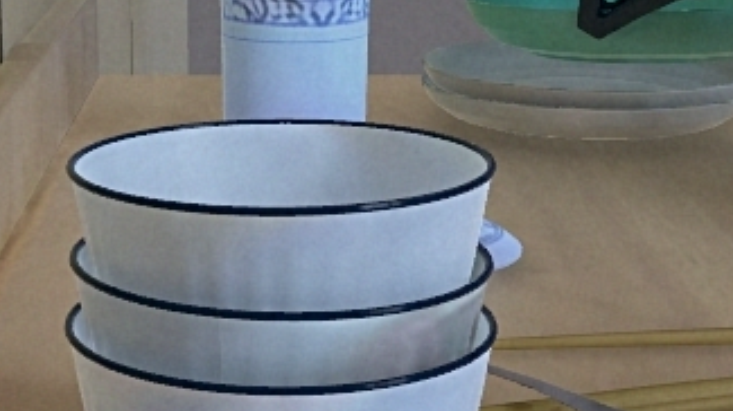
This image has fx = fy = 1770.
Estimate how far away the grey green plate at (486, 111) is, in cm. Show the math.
Physical size ≈ 16.7 cm
Edges: (437, 105), (732, 115)
Apparent size = √((732 - 437)² + (115 - 105)²) = 295 px
Distance = focal length · physical size / apparent size = 1770 · 16.7 / 295 = 100.2 cm
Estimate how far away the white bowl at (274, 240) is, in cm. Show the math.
Physical size ≈ 10.2 cm
Edges: (78, 215), (482, 215)
Apparent size = 482 - 78 = 404 px
Distance = focal length · physical size / apparent size = 1770 · 10.2 / 404 = 44.7 cm
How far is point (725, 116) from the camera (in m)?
1.00
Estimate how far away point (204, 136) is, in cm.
51.9
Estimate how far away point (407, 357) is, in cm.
43.7
